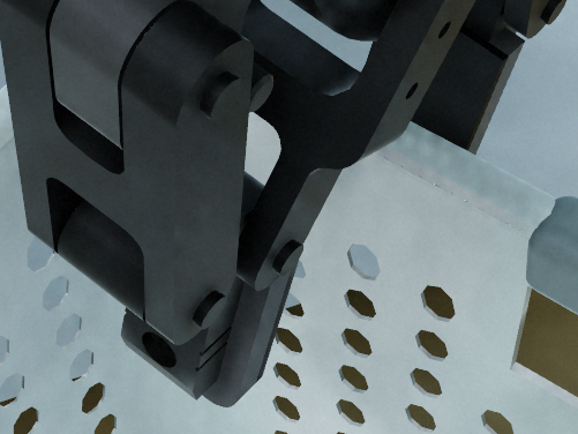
How far into the scene is the spot at pixel (x=398, y=10), counting from the camera, in m?
Approx. 0.200 m.
what depth is the spot at pixel (x=413, y=135) at
Measure in m.
Approx. 0.268 m.
Estimate the distance that separates the spot at pixel (x=291, y=316) and the spot at pixel (x=139, y=326). Measure in m.
Approx. 0.075 m.
Now determine: the spot at pixel (x=139, y=326) or the spot at pixel (x=291, y=316), which is farther from the camera?
The spot at pixel (x=291, y=316).
At what distance from the camera does the spot at pixel (x=402, y=180) appear, in m?
Approx. 0.269 m.
Work out how far the spot at pixel (x=30, y=215) is from the spot at pixel (x=402, y=180). Measure in m.
Approx. 0.078 m.
Estimate the camera's range to the spot at pixel (x=269, y=378). Measure in m.
Approx. 0.340 m.
